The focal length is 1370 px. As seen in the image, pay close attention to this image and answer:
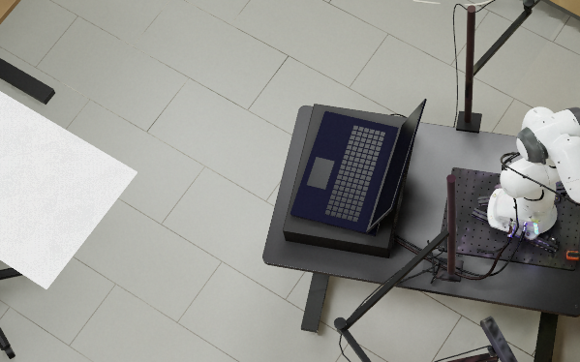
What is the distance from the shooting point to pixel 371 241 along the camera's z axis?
4.466 meters

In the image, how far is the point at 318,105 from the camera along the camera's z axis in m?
4.699

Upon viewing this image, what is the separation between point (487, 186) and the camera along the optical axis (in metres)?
4.591

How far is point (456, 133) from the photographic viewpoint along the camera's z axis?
4702 mm

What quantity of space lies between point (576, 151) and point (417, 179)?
962 millimetres

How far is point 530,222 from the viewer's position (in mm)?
4393

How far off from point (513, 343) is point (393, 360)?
0.454 meters

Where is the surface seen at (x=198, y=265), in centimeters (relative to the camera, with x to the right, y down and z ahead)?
(-36.3, 33.4, 541.0)

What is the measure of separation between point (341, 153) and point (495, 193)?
52.7 cm

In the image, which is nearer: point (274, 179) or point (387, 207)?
point (387, 207)

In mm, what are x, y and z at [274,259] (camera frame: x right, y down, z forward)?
(-52, 263, 4576)

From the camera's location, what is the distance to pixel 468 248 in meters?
4.504

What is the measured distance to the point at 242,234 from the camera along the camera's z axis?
17.878 ft

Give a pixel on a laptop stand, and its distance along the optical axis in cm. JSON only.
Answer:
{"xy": [346, 238], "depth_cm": 448.0}

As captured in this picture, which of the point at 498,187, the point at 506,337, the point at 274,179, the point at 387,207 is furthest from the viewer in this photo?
the point at 274,179

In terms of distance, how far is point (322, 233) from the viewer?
14.751ft

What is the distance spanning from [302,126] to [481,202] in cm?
68.9

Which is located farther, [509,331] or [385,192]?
[509,331]
